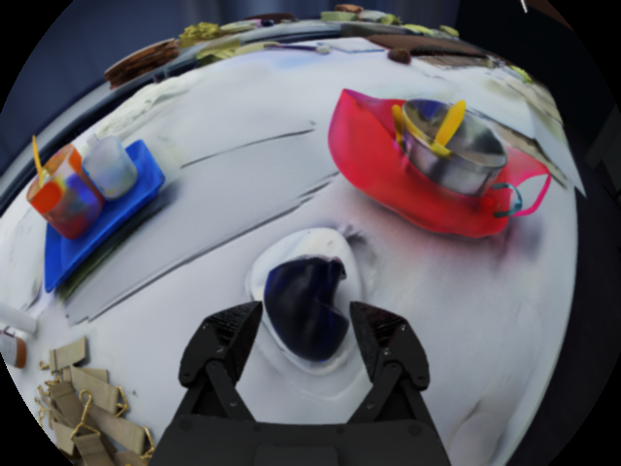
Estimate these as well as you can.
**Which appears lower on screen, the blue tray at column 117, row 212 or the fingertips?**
the fingertips

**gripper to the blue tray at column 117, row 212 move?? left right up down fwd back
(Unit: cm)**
32.2 to the left, 6.6 up and 12.7 forward

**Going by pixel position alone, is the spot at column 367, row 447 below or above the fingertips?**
below

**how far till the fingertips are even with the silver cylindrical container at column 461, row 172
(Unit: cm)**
3.2

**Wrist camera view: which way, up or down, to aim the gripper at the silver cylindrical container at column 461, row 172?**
up

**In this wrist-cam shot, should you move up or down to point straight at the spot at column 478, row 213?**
up

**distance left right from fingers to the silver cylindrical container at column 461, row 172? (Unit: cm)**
15.2 to the right

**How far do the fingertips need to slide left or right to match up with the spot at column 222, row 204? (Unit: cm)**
11.6 to the left

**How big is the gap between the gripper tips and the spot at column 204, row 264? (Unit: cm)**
13.7

